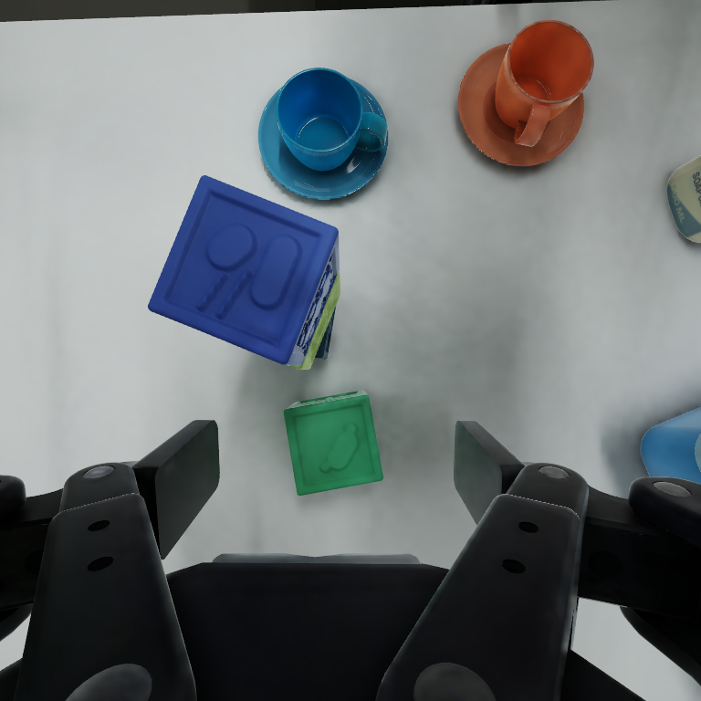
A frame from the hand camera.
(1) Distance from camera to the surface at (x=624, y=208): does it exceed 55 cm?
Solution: no
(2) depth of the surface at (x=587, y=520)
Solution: about 6.9 cm
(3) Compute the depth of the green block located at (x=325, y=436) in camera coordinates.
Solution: about 23.7 cm
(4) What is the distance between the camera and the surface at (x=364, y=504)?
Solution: about 28.7 cm
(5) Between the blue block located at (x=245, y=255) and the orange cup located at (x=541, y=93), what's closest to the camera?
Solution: the blue block
